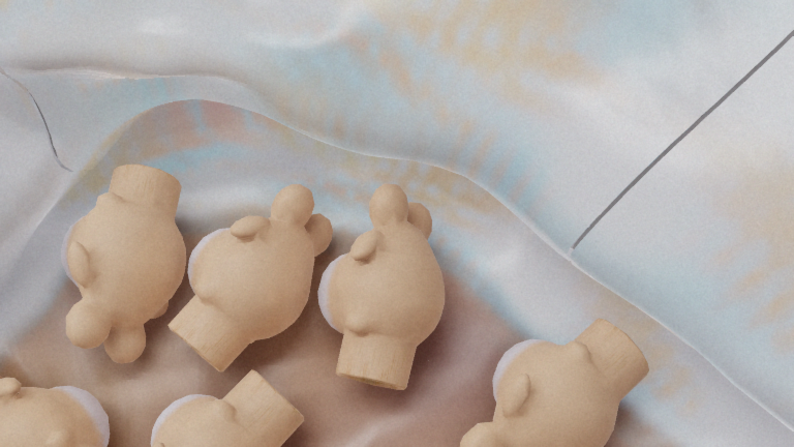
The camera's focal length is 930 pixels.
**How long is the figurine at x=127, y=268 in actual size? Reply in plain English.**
About 4.6 cm.

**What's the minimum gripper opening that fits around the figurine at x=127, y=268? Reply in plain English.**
2.9 cm or so.

